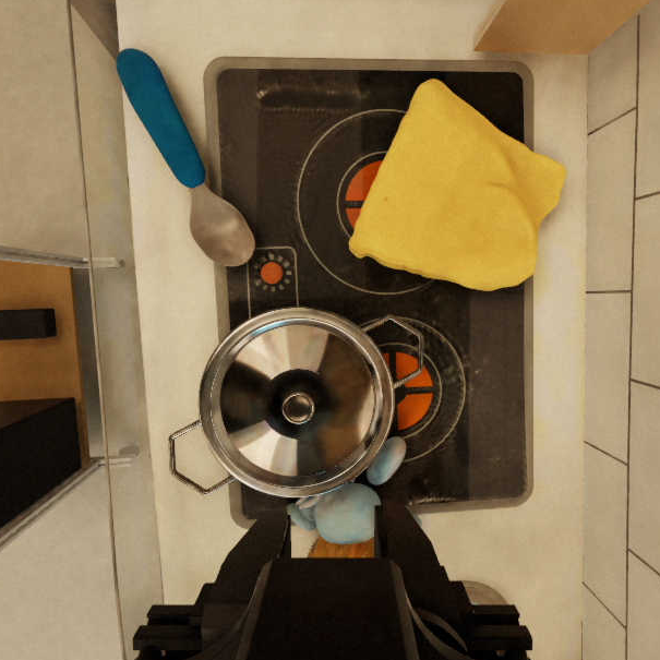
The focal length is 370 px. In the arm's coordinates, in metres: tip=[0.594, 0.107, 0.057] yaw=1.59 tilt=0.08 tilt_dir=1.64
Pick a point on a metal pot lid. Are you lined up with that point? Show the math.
Metal pot lid: at (311, 382)
Spot straight below the gripper: (329, 460)
Error right in the picture ≈ -0.009 m
Error up in the picture ≈ 0.044 m
Picture right, in the arm's axes = (cos(yaw), sin(yaw)) = (cos(1.59), sin(1.59)) = (-0.019, 1.000)
Picture up, in the arm's axes = (-sin(yaw), cos(yaw)) = (-1.000, -0.019)
Move = error right × picture right + error up × picture up = -0.009 × (-0.019, 1.000) + 0.044 × (-1.000, -0.019) = (-0.044, -0.010) m
New position = tip + move = (0.594, 0.107) + (-0.044, -0.010) = (0.550, 0.097) m
Distance to move = √((-0.044)² + (-0.010)²) = 0.045 m
Lined up (within 0.02 m)? 0.045 ≥ 0.02, so no
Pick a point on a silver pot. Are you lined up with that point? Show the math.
Silver pot: at (212, 372)
Spot straight below the gripper: (329, 460)
Error right in the picture ≈ -0.060 m
Error up in the picture ≈ 0.050 m
Picture right, in the arm's axes = (cos(yaw), sin(yaw)) = (cos(1.59), sin(1.59)) = (-0.019, 1.000)
Picture up, in the arm's axes = (-sin(yaw), cos(yaw)) = (-1.000, -0.019)
Move = error right × picture right + error up × picture up = -0.060 × (-0.019, 1.000) + 0.050 × (-1.000, -0.019) = (-0.049, -0.061) m
New position = tip + move = (0.594, 0.107) + (-0.049, -0.061) = (0.545, 0.046) m
Distance to move = √((-0.049)² + (-0.061)²) = 0.078 m
Lined up (within 0.02 m)? 0.078 ≥ 0.02, so no
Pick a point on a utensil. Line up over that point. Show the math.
Utensil: at (208, 219)
Spot straight below the gripper: (329, 460)
Error right in the picture ≈ -0.067 m
Error up in the picture ≈ 0.132 m
Picture right, in the arm's axes = (cos(yaw), sin(yaw)) = (cos(1.59), sin(1.59)) = (-0.019, 1.000)
Picture up, in the arm's axes = (-sin(yaw), cos(yaw)) = (-1.000, -0.019)
Move = error right × picture right + error up × picture up = -0.067 × (-0.019, 1.000) + 0.132 × (-1.000, -0.019) = (-0.131, -0.070) m
New position = tip + move = (0.594, 0.107) + (-0.131, -0.070) = (0.463, 0.037) m
Distance to move = √((-0.131)² + (-0.070)²) = 0.149 m
Lined up before moving (within 0.02 m)? 0.149 ≥ 0.02, so no
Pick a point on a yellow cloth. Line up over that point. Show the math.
Yellow cloth: at (450, 213)
Spot straight below the gripper: (329, 460)
Error right in the picture ≈ 0.069 m
Error up in the picture ≈ 0.136 m
Picture right, in the arm's axes = (cos(yaw), sin(yaw)) = (cos(1.59), sin(1.59)) = (-0.019, 1.000)
Picture up, in the arm's axes = (-sin(yaw), cos(yaw)) = (-1.000, -0.019)
Move = error right × picture right + error up × picture up = 0.069 × (-0.019, 1.000) + 0.136 × (-1.000, -0.019) = (-0.137, 0.066) m
New position = tip + move = (0.594, 0.107) + (-0.137, 0.066) = (0.457, 0.173) m
Distance to move = √((-0.137)² + 0.066²) = 0.152 m
Lined up before moving (within 0.02 m)? 0.152 ≥ 0.02, so no
